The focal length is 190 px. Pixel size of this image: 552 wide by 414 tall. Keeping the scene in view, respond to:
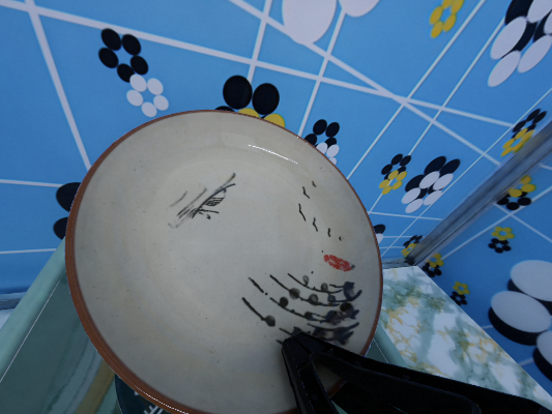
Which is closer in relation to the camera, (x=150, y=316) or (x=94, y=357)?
(x=150, y=316)

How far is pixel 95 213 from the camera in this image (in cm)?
7.9

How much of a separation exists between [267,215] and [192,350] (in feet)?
0.300

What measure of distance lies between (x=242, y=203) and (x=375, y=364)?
11.1 centimetres

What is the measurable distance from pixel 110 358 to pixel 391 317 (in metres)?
0.493

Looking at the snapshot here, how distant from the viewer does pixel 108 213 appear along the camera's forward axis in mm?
85

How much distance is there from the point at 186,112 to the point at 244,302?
5.06 inches

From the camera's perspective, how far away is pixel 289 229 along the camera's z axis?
15.0cm

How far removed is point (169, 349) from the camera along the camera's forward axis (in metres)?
0.076

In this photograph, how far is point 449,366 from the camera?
0.378 metres

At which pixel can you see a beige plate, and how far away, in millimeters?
[186, 278], 101 millimeters

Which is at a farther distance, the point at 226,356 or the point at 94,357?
the point at 94,357

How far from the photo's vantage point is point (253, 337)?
0.101 meters

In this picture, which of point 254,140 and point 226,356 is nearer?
point 226,356

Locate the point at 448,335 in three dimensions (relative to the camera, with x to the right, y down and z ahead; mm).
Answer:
(338, 258, 430)

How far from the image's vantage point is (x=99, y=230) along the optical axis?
0.259 ft

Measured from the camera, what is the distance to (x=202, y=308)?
98 millimetres

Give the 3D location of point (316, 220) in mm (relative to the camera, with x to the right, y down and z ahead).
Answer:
(31, 12, 164)
